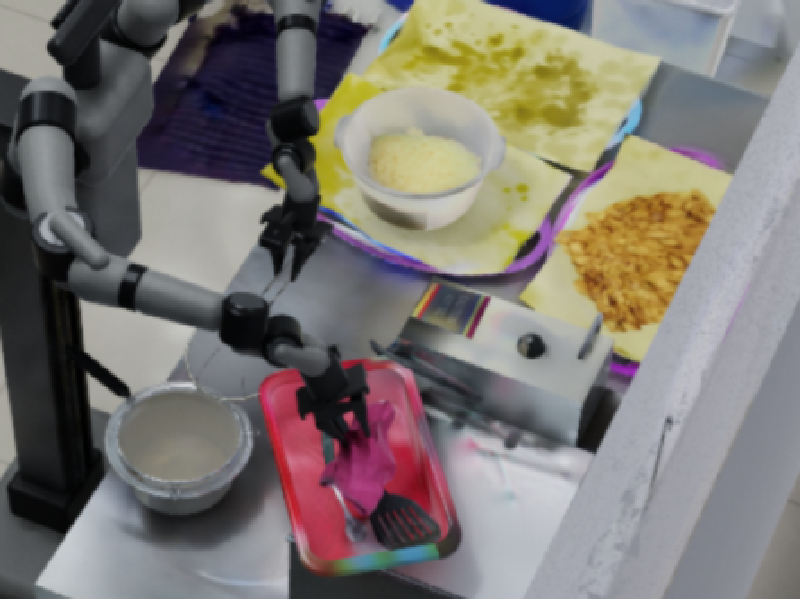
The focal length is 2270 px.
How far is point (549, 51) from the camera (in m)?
4.164
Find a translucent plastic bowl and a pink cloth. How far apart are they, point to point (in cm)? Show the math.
Translucent plastic bowl: at (382, 113), depth ≈ 394.6 cm
Pink cloth: at (368, 476), depth ≈ 315.6 cm
Offset across the image ≈ 64.5 cm
Depth offset = 394.6 − 315.6 = 79.0 cm
Total distance = √(offset across the image² + depth offset²) = √(64.5² + 79.0²) = 102.0 cm
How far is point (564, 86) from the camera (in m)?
4.121
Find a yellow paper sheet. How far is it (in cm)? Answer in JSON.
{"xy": [635, 171], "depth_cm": 398.6}
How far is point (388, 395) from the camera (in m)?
3.358
